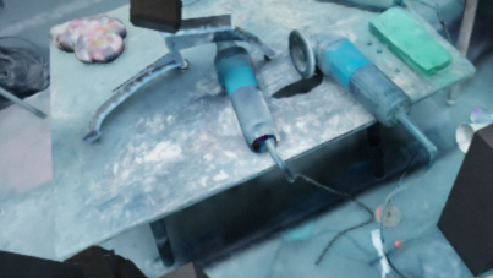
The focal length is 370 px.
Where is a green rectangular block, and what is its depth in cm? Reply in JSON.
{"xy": [383, 27], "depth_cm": 70.1}
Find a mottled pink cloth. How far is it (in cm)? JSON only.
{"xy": [99, 36], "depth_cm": 81.1}
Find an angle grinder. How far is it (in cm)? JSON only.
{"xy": [363, 72], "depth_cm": 59.7}
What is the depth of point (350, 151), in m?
1.039
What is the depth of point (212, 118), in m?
0.685
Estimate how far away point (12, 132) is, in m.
1.281
